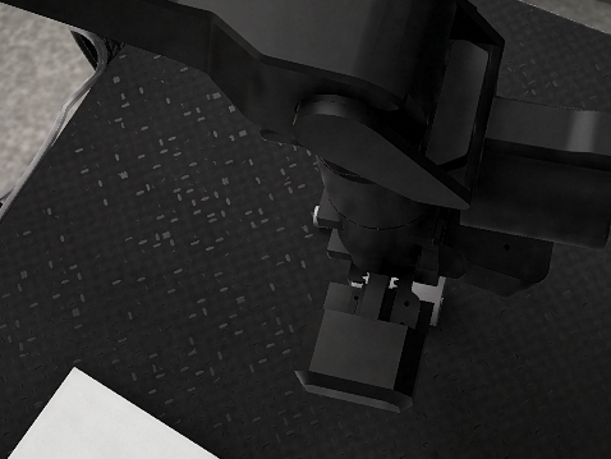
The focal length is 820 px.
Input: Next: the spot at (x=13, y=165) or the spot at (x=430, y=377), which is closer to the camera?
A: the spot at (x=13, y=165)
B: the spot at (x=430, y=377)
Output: B
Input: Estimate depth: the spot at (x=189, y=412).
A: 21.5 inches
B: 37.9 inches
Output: A
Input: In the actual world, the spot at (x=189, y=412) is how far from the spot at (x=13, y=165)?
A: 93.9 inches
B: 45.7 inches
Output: B
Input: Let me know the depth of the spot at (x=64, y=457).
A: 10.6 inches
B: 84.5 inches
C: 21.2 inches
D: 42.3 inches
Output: C
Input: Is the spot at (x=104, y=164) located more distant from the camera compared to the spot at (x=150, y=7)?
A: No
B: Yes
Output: B
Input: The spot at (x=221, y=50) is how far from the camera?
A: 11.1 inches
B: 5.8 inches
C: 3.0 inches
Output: A
